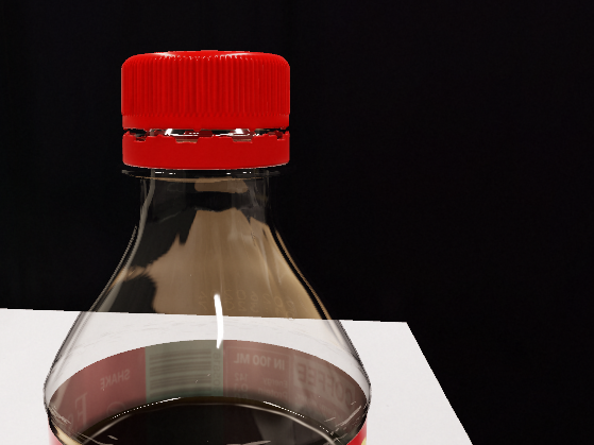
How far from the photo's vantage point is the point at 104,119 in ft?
3.693

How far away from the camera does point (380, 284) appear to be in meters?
1.403

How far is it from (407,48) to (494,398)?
773mm

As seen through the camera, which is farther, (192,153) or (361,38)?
(361,38)

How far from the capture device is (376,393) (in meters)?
0.351

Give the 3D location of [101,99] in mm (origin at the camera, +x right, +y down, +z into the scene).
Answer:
(-356, -225, 1116)

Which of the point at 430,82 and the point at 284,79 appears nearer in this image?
the point at 284,79

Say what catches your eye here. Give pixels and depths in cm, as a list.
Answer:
- red bottle cap [237, 76]: 9.9 cm

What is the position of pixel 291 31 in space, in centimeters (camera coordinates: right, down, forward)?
(-1.5, -40.8, 136.9)

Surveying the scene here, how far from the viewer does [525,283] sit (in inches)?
55.02

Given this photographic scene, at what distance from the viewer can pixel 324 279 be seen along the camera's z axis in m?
1.436

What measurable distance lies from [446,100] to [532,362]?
0.593 meters

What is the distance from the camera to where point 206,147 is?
0.099m

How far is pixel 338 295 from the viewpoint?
4.706 feet

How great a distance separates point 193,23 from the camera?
48.73 inches

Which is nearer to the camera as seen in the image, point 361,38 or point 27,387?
point 27,387

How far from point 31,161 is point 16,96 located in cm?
12.2

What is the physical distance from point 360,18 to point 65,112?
0.632 m
